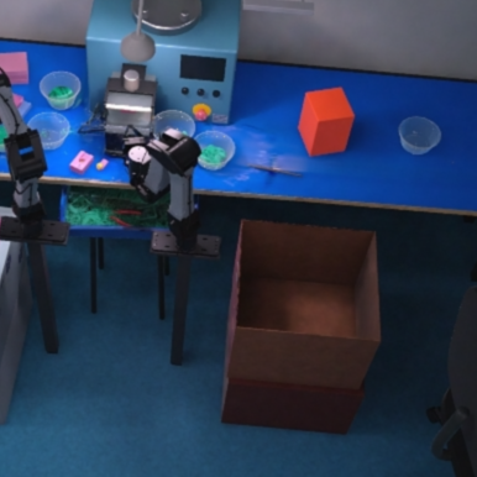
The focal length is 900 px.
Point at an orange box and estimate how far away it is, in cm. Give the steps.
Location: (326, 136)
Endpoints: (321, 90), (331, 153)
Size in the image = √((331 − 321)² + (153 − 90)²) = 64 px
Real size ≈ 20.8 cm
Depth = focal length × real size ÷ size in the image = 900 × 20.8 ÷ 64 = 292.5 cm
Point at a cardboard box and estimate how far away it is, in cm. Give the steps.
Location: (308, 324)
Endpoints: (299, 384), (313, 226)
Size in the image = √((313 − 299)² + (384 − 226)²) = 159 px
Real size ≈ 51.0 cm
Depth = focal length × real size ÷ size in the image = 900 × 51.0 ÷ 159 = 288.7 cm
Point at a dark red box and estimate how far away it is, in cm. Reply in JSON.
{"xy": [340, 403], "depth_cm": 297.5}
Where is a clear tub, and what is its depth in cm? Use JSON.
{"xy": [226, 146], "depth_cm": 291.3}
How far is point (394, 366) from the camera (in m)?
3.343
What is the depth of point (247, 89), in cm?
309.9
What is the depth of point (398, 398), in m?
3.269
